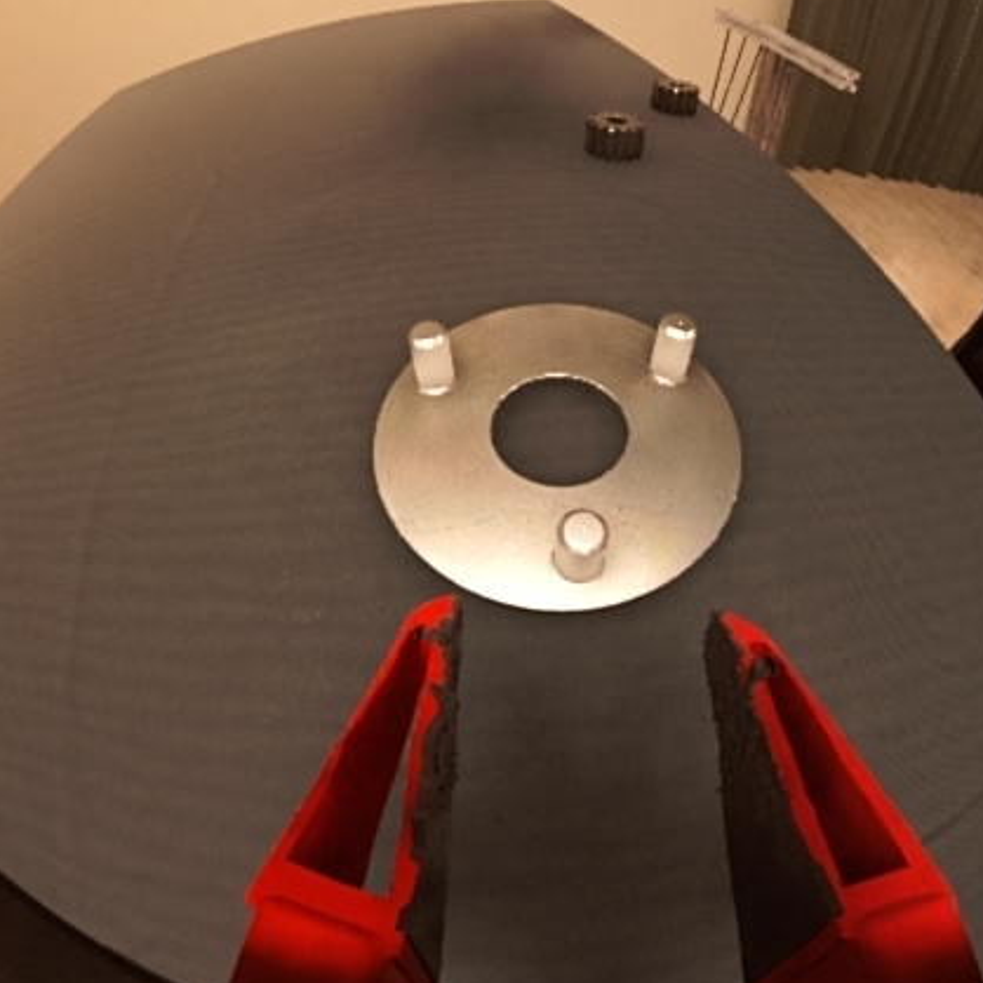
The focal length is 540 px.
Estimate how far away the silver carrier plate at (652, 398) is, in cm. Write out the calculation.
Actual span ~ 13.3 cm
Edge pixels: (374, 459), (740, 459)
Span in pixels = 740 - 374 = 366 px
Distance from the camera = focal length * actual span / span in pixels = 540 * 13.3 / 366 = 19.6 cm
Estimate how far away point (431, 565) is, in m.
0.166
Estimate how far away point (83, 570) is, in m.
0.163
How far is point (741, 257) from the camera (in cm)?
27.6
